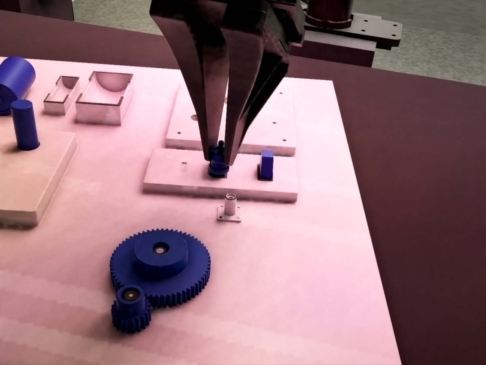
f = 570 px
Q1. Quick check: width of the blue cylinder seen at 22,134?
A1. I'd put it at 1.6 centimetres.

Q2. How long is the blue cylinder seen at 22,134, as best you can tell?
A2. 3.9 centimetres, roughly.

Q3. width check, the blue gear seen at 120,315 vs 0.94 centimetres: is it wider
Write 1 for yes and 0 for no.
A3. 1

